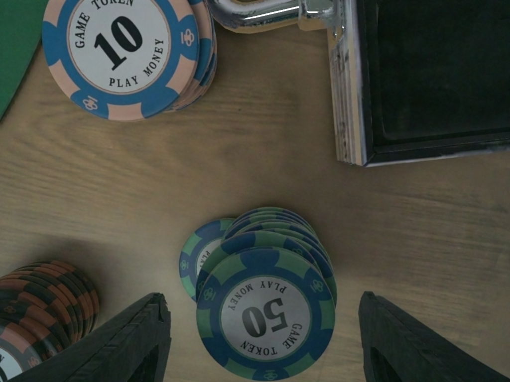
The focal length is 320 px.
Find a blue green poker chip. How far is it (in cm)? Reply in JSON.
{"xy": [262, 314], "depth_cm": 9.0}
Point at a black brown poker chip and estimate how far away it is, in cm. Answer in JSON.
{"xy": [43, 332], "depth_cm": 10.2}
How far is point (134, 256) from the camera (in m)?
0.130
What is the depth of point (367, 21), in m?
0.093
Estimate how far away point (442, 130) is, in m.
0.101
